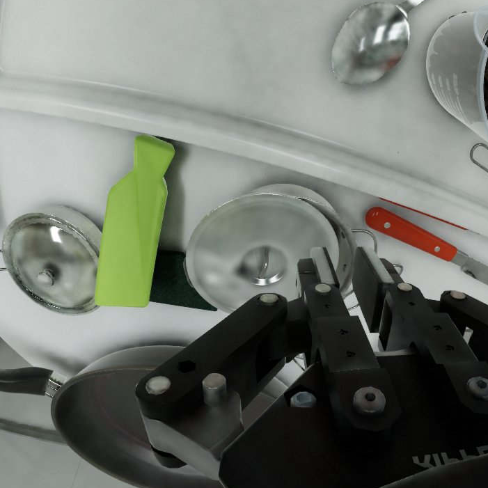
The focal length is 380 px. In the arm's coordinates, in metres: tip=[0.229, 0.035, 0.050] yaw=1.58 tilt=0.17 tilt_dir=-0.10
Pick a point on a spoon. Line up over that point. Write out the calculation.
Spoon: pixel (374, 55)
Where the gripper would land: (315, 179)
Error right in the picture ≈ 0.031 m
Error up in the picture ≈ 0.087 m
Picture right, in the arm's axes = (cos(yaw), sin(yaw)) = (cos(1.58), sin(1.58)) = (-0.009, 1.000)
Picture up, in the arm's axes = (-sin(yaw), cos(yaw)) = (-1.000, -0.009)
Move = error right × picture right + error up × picture up = 0.031 × (-0.009, 1.000) + 0.087 × (-1.000, -0.009) = (-0.087, 0.030) m
New position = tip + move = (0.229, 0.035) + (-0.087, 0.030) = (0.142, 0.065) m
Length of the move = √((-0.087)² + 0.030²) = 0.092 m
Already lined up (within 0.02 m)? 0.092 ≥ 0.02, so no
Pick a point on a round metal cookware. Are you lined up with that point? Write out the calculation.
Round metal cookware: pixel (49, 280)
Where the gripper would land: (315, 179)
Error right in the picture ≈ -0.198 m
Error up in the picture ≈ -0.059 m
Picture right, in the arm's axes = (cos(yaw), sin(yaw)) = (cos(1.58), sin(1.58)) = (-0.009, 1.000)
Picture up, in the arm's axes = (-sin(yaw), cos(yaw)) = (-1.000, -0.009)
Move = error right × picture right + error up × picture up = -0.198 × (-0.009, 1.000) + (-0.059) × (-1.000, -0.009) = (0.061, -0.197) m
New position = tip + move = (0.229, 0.035) + (0.061, -0.197) = (0.290, -0.162) m
Length of the move = √(0.061² + (-0.197)²) = 0.206 m
Lined up (within 0.02 m)? 0.206 ≥ 0.02, so no
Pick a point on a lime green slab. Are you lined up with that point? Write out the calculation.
Lime green slab: pixel (122, 230)
Where the gripper would land: (315, 179)
Error right in the picture ≈ -0.130 m
Error up in the picture ≈ -0.023 m
Picture right, in the arm's axes = (cos(yaw), sin(yaw)) = (cos(1.58), sin(1.58)) = (-0.009, 1.000)
Picture up, in the arm's axes = (-sin(yaw), cos(yaw)) = (-1.000, -0.009)
Move = error right × picture right + error up × picture up = -0.130 × (-0.009, 1.000) + (-0.023) × (-1.000, -0.009) = (0.024, -0.130) m
New position = tip + move = (0.229, 0.035) + (0.024, -0.130) = (0.253, -0.095) m
Length of the move = √(0.024² + (-0.130)²) = 0.132 m
Lined up (within 0.02 m)? 0.132 ≥ 0.02, so no
